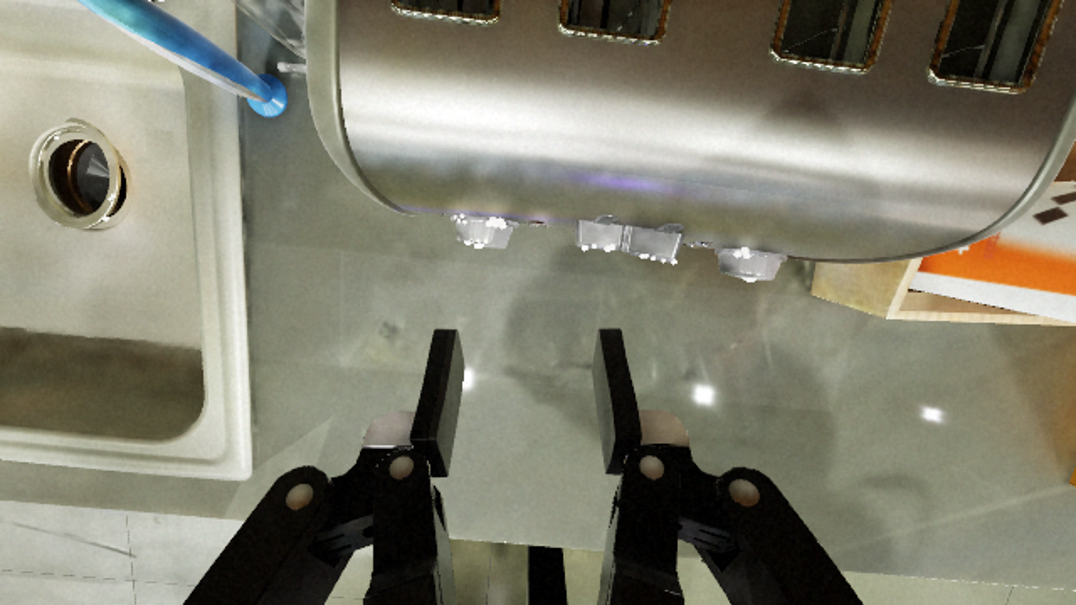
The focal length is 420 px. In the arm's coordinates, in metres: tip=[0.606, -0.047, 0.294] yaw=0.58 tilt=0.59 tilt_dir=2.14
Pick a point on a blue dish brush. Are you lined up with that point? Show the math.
Blue dish brush: at (165, 31)
Spot straight below the gripper: (533, 261)
Gap right in the picture ≈ -0.190 m
Gap up in the picture ≈ 0.134 m
Picture right, in the arm's axes = (cos(yaw), sin(yaw)) = (cos(0.58), sin(0.58)) = (0.836, 0.548)
Picture up, in the arm's axes = (-sin(yaw), cos(yaw)) = (-0.548, 0.836)
Move = gap right × picture right + gap up × picture up = -0.190 × (0.836, 0.548) + 0.134 × (-0.548, 0.836) = (-0.232, 0.008) m
Target = tip + move = (0.606, -0.047) + (-0.232, 0.008) = (0.374, -0.039) m
Length of the move = √((-0.232)² + 0.008²) = 0.232 m
Lined up (within 0.02 m)? 0.232 ≥ 0.02, so no
